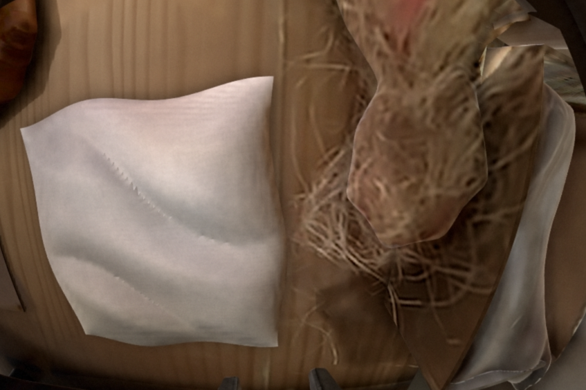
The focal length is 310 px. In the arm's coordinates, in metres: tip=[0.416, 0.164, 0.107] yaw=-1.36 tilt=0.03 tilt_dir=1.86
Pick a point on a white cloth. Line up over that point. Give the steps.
White cloth: pixel (198, 240)
Spot straight below the gripper: (269, 279)
Gap right in the picture ≈ -0.033 m
Gap up in the picture ≈ 0.024 m
Picture right, in the arm's axes = (cos(yaw), sin(yaw)) = (cos(-1.36), sin(-1.36)) = (0.209, -0.978)
Picture up, in the arm's axes = (-sin(yaw), cos(yaw)) = (0.978, 0.209)
Move = gap right × picture right + gap up × picture up = -0.033 × (0.209, -0.978) + 0.024 × (0.978, 0.209) = (0.017, 0.037) m
Goal = tip + move = (0.416, 0.164) + (0.017, 0.037) = (0.433, 0.201) m
Length of the move = √(0.017² + 0.037²) = 0.041 m
Already lined up (within 0.02 m)? 0.041 ≥ 0.02, so no
